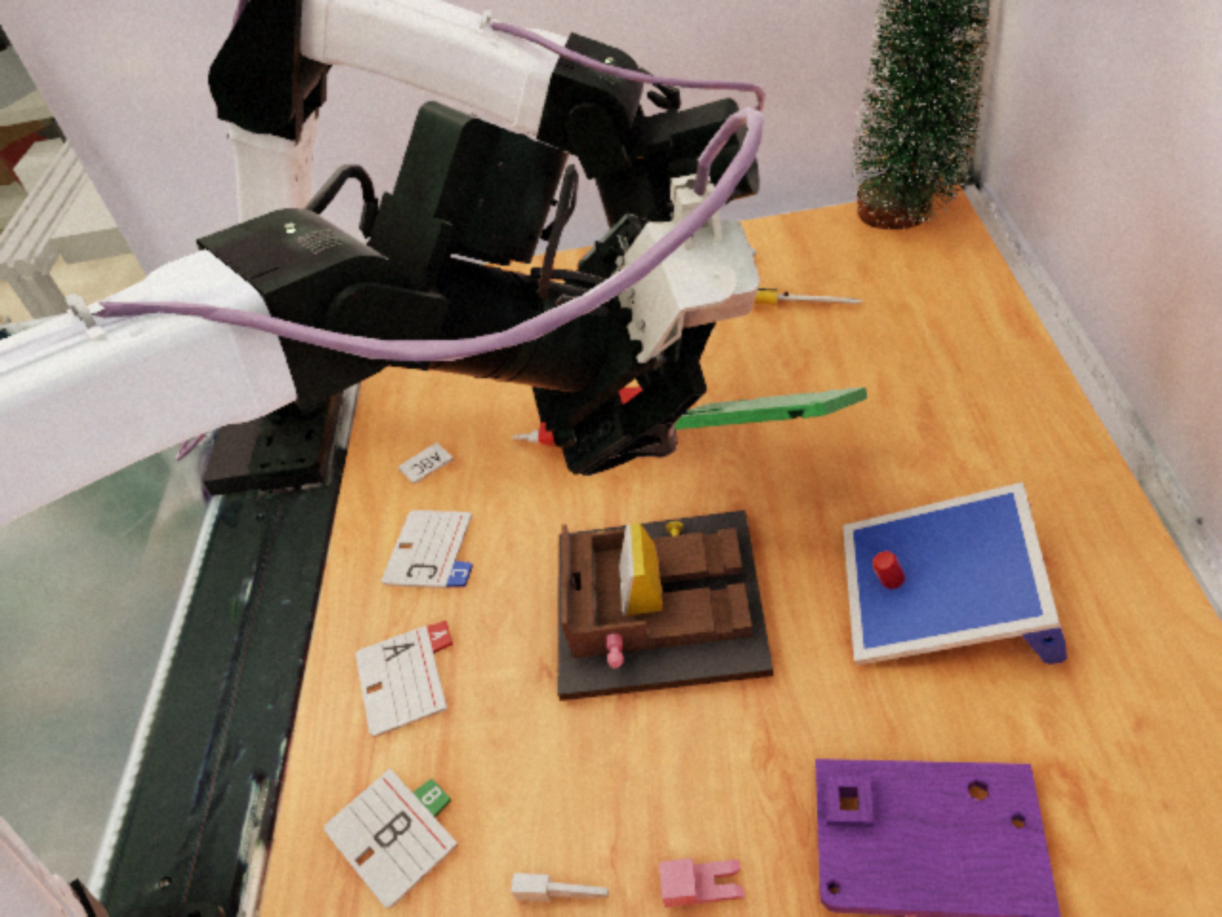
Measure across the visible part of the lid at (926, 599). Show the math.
Actual size ≈ 14.4 cm
Endpoints: (851, 617), (1046, 571)
Size in the image = √((1046 − 851)² + (617 − 571)²) = 200 px
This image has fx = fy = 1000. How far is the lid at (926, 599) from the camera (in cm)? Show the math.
Depth = focal length × actual size ÷ size in the image = 1000 × 14.4 ÷ 200 = 72.0 cm
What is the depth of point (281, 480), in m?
0.993
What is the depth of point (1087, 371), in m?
0.959
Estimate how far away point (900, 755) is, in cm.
69.8
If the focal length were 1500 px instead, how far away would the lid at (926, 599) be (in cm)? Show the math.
Depth = focal length × actual size ÷ size in the image = 1500 × 14.4 ÷ 200 = 108.0 cm
